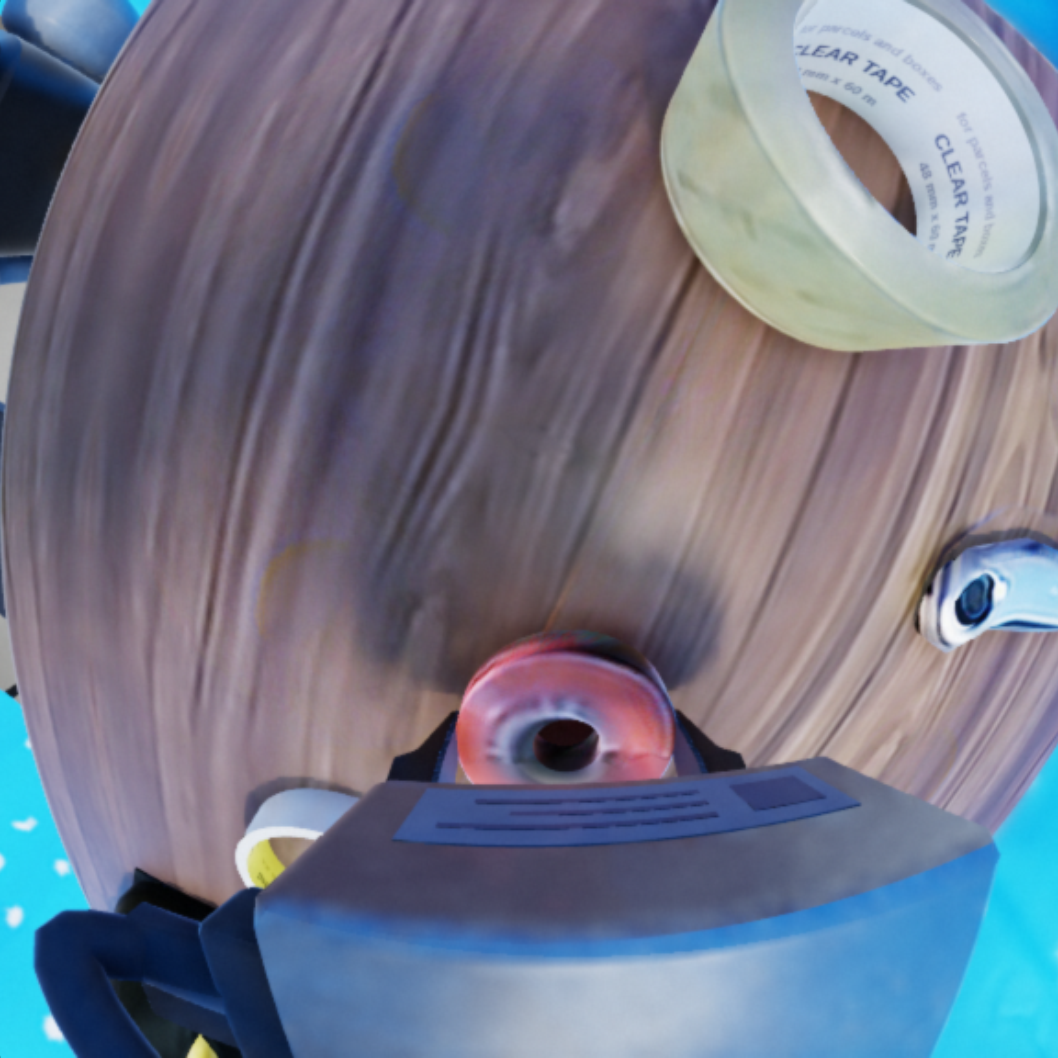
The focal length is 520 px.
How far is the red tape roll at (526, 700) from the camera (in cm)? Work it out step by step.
True size ~ 6.2 cm
Edges: (461, 707), (671, 707)
Size in pixels = 671 - 461 = 210 px
Distance from the camera = focal length * true size / size in pixels = 520 * 6.2 / 210 = 15.4 cm
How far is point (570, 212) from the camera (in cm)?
13.5
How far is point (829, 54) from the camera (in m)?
0.096
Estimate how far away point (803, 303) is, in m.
0.112
